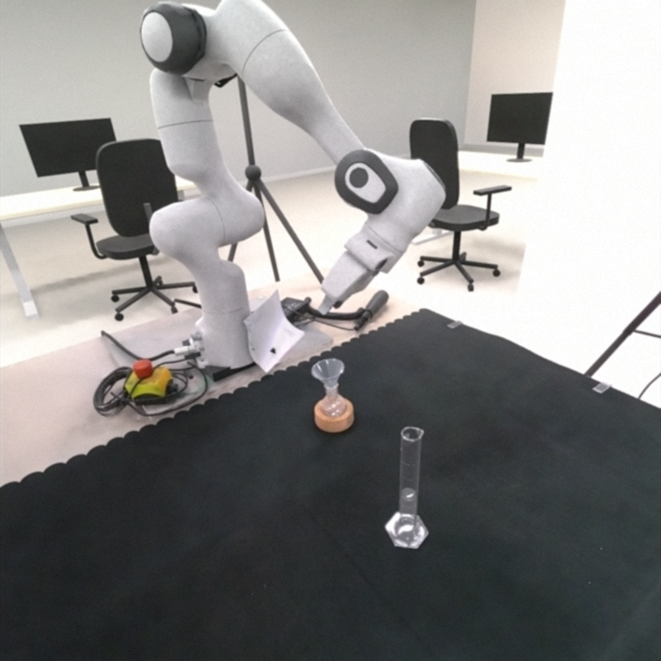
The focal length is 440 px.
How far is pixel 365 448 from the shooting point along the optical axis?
2.772 feet

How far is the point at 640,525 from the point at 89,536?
86.3cm

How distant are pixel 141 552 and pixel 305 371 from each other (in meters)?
0.530

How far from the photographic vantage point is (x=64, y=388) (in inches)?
42.51

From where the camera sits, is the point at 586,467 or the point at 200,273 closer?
the point at 586,467

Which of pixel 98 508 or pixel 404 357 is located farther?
pixel 404 357

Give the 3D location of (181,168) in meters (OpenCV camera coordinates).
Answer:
(-0.294, -0.318, 0.863)

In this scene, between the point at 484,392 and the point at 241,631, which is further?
the point at 484,392

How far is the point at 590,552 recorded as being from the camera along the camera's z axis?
25.04 inches

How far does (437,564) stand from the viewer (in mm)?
633

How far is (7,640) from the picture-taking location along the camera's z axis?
57.3cm

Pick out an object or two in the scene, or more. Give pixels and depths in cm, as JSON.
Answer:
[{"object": "brown ring", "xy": [320, 419], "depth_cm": 88.5}, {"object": "clear graduated cylinder", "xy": [412, 531], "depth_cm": 66.4}, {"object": "clear round bottom flask", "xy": [333, 403], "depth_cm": 88.1}, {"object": "handheld switch", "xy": [372, 307], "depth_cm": 130.3}, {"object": "clear funnel", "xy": [330, 375], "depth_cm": 88.0}]

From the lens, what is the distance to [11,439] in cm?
92.3

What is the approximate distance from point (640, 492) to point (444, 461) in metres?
0.313

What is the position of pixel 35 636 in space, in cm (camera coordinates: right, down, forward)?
(-38.6, 40.1, 57.5)

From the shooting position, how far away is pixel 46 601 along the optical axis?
2.018 feet

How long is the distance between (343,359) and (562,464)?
53.8 cm

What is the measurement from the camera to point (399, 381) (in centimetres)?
102.9
